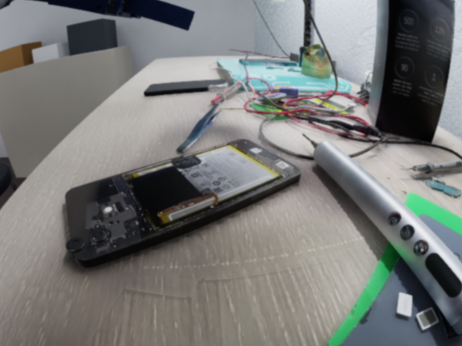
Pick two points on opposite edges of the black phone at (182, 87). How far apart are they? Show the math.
Actual size ≈ 15.1 cm
Edges: (144, 90), (227, 84)
Size in the image = sqrt((227 - 144)^2 + (90 - 84)^2) = 83 px
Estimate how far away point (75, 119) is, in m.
1.39
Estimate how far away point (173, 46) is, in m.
1.56
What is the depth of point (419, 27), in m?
0.18
